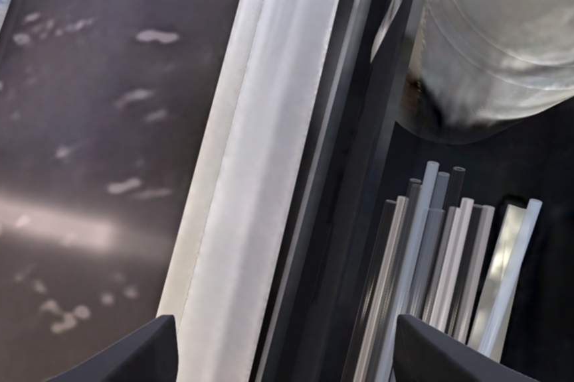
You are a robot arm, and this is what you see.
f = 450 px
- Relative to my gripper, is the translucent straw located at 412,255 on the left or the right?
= right
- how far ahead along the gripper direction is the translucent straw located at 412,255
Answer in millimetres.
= 125
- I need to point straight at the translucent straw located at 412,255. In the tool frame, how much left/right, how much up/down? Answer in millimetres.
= 69 right / 46 down
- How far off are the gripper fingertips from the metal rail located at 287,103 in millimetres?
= 156
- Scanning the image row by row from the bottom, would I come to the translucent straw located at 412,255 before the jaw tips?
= no
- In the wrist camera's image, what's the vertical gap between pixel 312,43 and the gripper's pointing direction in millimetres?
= 58 up
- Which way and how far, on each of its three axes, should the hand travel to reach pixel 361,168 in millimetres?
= 31 right / 14 up / 84 forward
